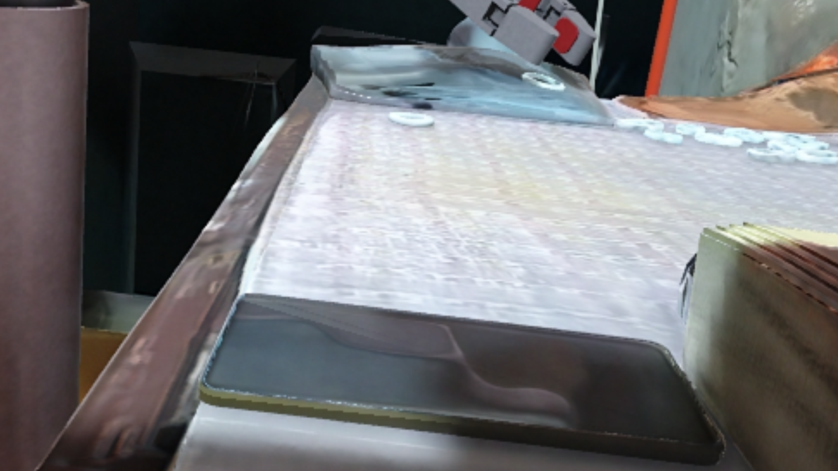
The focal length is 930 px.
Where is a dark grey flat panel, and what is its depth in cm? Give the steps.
Pixel: (345, 342)
Edge pixels: (214, 346), (704, 406)
Apparent size = √((704 − 214)² + (406 − 346)²) = 494 px
Physical size ≈ 16.5 cm
Distance = focal length × physical size ÷ apparent size = 930 × 16.5 ÷ 494 = 31.1 cm
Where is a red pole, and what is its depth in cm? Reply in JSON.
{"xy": [669, 2], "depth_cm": 130.4}
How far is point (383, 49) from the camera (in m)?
1.063
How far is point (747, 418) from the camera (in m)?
0.293
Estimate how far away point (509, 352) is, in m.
0.335
